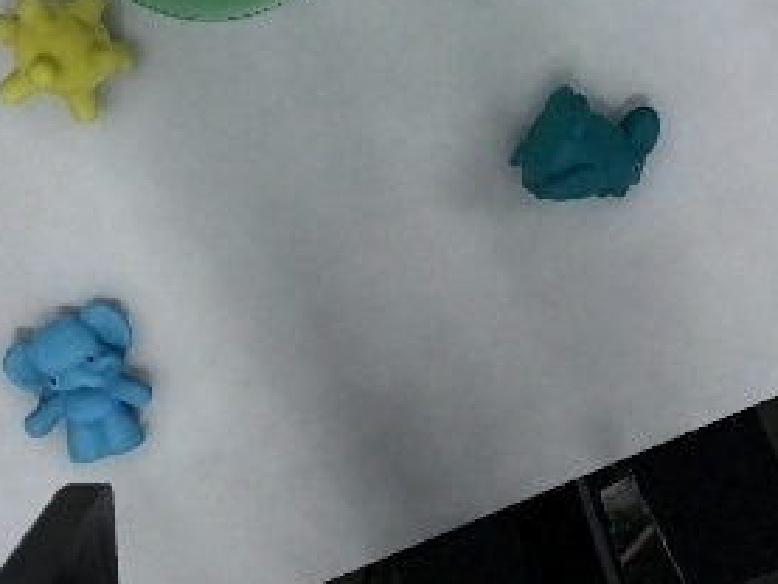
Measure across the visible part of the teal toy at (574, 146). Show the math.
Actual size ~ 6.6 cm
Edges: (527, 134), (643, 165)
Size in the image = sqrt((643 - 527)**2 + (165 - 134)**2) = 120 px
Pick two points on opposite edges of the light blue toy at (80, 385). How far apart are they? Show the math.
Actual size ~ 8.7 cm
Edges: (56, 320), (107, 454)
Size in the image = sqrt((107 - 56)**2 + (454 - 320)**2) = 143 px
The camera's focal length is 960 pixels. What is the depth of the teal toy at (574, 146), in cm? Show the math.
Distance = focal length * actual size / size in the image = 960 * 6.6 / 120 = 52.8 cm
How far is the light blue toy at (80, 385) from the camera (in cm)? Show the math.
Distance = focal length * actual size / size in the image = 960 * 8.7 / 143 = 58.4 cm
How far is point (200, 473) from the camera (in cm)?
59.8
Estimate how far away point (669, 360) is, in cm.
57.2
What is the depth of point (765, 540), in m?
1.199
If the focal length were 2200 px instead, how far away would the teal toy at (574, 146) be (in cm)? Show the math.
Distance = focal length * actual size / size in the image = 2200 * 6.6 / 120 = 121.0 cm
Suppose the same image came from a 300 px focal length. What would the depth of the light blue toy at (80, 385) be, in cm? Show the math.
Distance = focal length * actual size / size in the image = 300 * 8.7 / 143 = 18.3 cm
